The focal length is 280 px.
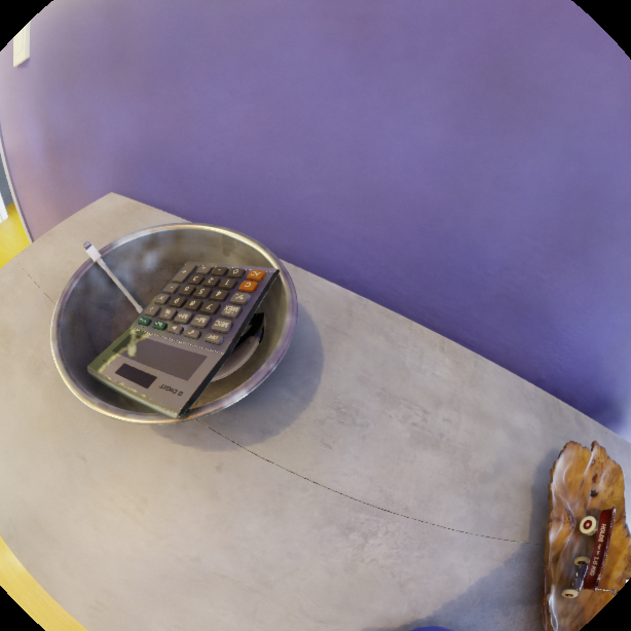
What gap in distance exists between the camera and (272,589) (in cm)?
13.2

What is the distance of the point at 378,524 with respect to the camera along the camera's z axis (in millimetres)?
179

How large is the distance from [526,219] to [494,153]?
74mm

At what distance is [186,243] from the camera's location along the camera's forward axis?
0.258 m

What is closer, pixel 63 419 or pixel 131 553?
pixel 131 553

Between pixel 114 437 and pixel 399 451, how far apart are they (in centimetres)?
24.6

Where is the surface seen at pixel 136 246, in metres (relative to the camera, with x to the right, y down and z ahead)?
(-0.173, -0.068, 0.230)

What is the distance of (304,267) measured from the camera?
371mm

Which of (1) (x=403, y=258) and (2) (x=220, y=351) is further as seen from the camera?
(1) (x=403, y=258)

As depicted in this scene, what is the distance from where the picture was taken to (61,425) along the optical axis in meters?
0.162

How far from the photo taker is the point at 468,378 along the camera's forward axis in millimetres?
298

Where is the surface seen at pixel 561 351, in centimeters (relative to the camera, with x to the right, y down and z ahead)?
(34.5, 5.0, 28.9)

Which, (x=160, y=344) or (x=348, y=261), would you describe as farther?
(x=348, y=261)

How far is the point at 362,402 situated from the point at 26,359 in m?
0.356

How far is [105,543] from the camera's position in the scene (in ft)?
0.387

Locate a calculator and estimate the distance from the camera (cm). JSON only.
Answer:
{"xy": [196, 350], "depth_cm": 17.1}

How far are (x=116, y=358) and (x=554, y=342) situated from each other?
48.0cm

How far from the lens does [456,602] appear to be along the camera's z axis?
0.130 meters
